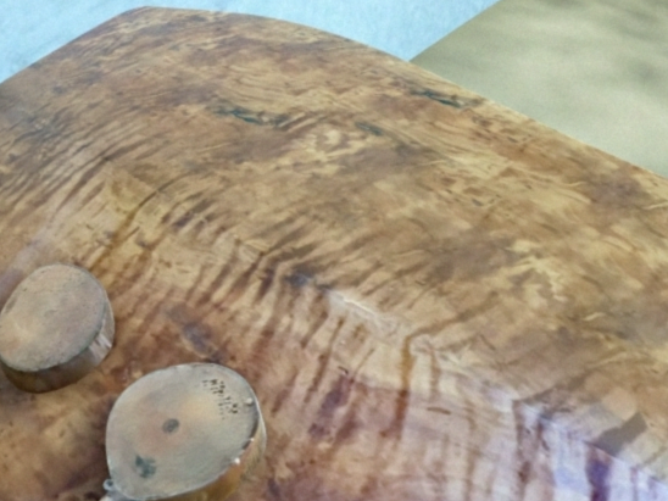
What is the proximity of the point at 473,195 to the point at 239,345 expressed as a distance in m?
0.182

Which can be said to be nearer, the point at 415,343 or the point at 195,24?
the point at 415,343

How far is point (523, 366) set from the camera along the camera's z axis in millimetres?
290

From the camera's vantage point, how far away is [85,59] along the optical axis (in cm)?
57.4

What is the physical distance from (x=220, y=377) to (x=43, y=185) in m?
0.251

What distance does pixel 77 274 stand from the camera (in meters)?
0.324

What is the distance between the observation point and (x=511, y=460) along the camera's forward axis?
0.831ft

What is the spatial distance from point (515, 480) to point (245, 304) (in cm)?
16.9

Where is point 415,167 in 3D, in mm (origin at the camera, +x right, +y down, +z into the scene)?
(55, -57, 408)

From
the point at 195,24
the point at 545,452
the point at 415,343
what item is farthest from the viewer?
the point at 195,24

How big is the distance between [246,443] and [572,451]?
0.150 metres

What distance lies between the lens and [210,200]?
0.391 m

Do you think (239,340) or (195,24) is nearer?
(239,340)

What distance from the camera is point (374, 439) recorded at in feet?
0.868

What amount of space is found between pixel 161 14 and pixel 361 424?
557mm

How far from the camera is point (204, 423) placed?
25.0cm

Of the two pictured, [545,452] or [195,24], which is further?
[195,24]

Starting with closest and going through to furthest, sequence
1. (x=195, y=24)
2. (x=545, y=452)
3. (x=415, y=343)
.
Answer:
(x=545, y=452) → (x=415, y=343) → (x=195, y=24)

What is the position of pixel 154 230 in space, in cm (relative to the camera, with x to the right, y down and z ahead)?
(-11.4, -1.4, 37.3)

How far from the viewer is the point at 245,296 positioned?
330mm

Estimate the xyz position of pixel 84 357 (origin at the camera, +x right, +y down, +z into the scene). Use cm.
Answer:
(-12.9, 5.2, 28.8)

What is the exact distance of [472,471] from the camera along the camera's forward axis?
0.251m

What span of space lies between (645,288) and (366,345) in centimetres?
17.3
